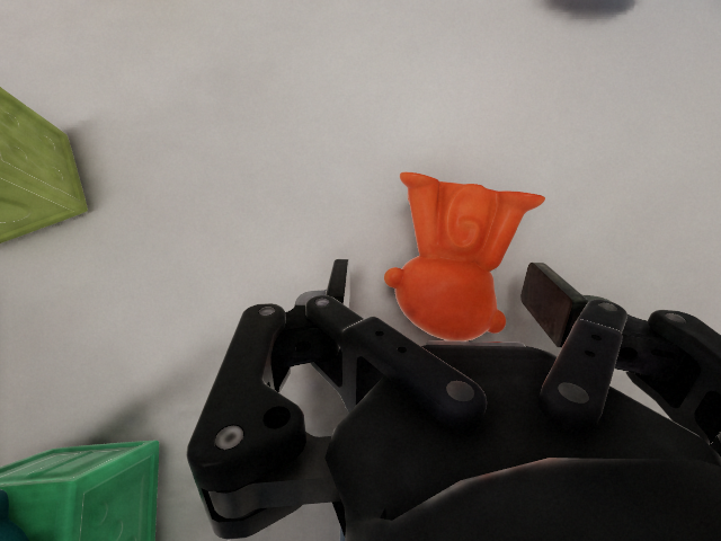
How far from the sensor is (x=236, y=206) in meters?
0.197

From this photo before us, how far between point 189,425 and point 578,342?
7.05 inches

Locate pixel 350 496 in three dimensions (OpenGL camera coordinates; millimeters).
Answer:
(-2, -42, -62)

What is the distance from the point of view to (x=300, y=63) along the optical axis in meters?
0.218

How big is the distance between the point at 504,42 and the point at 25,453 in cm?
36.7

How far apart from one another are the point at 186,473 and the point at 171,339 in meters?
0.068

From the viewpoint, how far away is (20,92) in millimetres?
210

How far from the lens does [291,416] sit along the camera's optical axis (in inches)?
2.89

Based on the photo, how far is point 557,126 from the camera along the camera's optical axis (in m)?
0.211

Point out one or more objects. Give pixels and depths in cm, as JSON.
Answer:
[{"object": "orange toy", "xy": [450, 214], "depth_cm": 15.4}]

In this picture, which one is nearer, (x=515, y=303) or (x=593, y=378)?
(x=593, y=378)

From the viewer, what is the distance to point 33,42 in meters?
0.218

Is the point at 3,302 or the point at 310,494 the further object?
the point at 3,302

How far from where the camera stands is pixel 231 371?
0.280 ft

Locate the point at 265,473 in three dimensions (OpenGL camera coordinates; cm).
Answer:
(-2.0, -4.3, -7.0)

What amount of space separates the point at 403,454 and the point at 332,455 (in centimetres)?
1.5

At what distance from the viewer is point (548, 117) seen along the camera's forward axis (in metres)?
0.212

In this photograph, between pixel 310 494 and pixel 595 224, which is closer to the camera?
pixel 310 494
